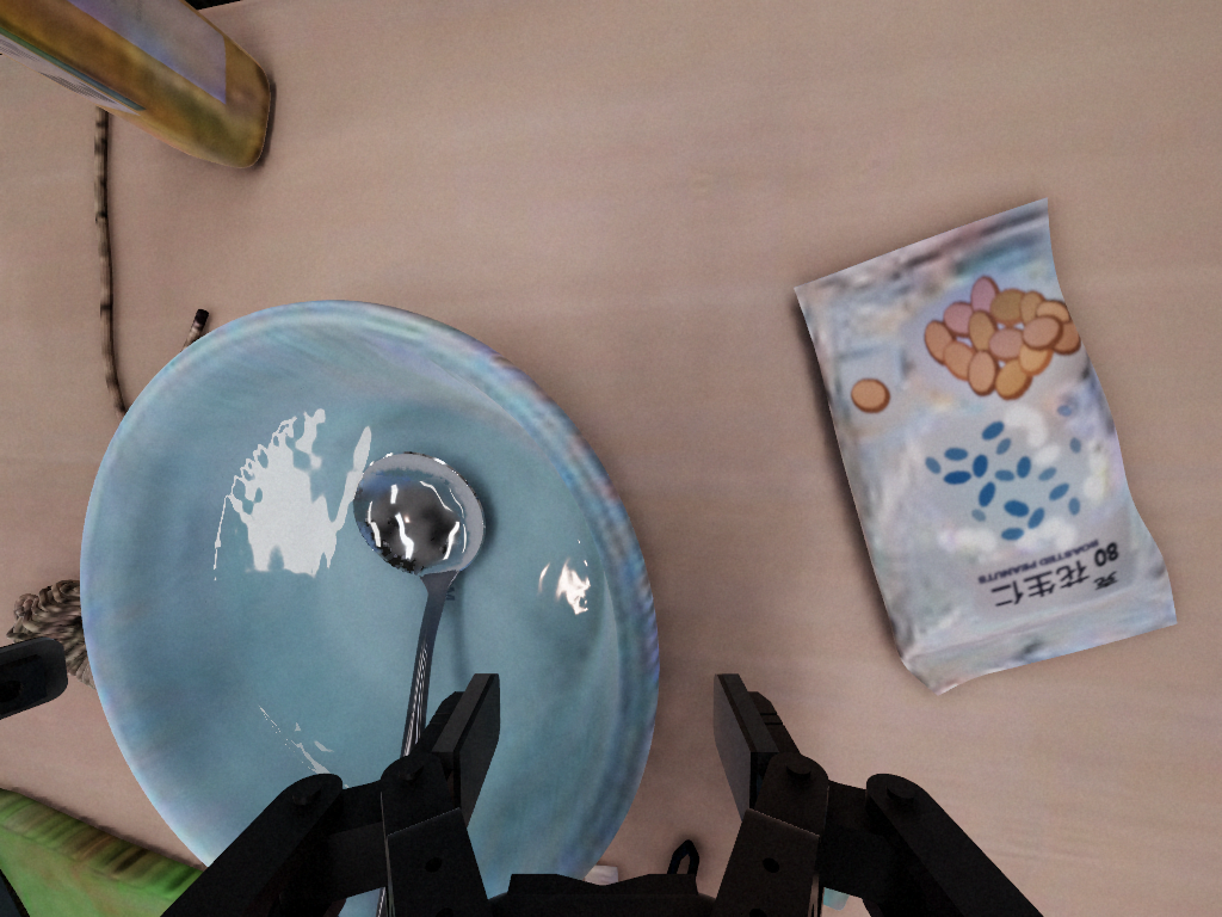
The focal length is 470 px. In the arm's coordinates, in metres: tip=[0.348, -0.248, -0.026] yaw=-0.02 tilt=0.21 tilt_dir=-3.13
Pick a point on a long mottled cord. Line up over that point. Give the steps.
Long mottled cord: pixel (109, 287)
Where the gripper would land: (618, 670)
Error right in the picture ≈ -0.354 m
Error up in the picture ≈ 0.172 m
Picture right, in the arm's axes = (cos(yaw), sin(yaw)) = (cos(-0.02), sin(-0.02)) = (1.000, -0.020)
Picture up, in the arm's axes = (-sin(yaw), cos(yaw)) = (0.020, 1.000)
Move = error right × picture right + error up × picture up = -0.354 × (1.000, -0.020) + 0.172 × (0.020, 1.000) = (-0.351, 0.179) m
Target = tip + move = (0.348, -0.248) + (-0.351, 0.179) = (-0.003, -0.069) m
Distance to move = √((-0.351)² + 0.179²) = 0.394 m
Lined up before moving (within 0.02 m)? 0.394 ≥ 0.02, so no
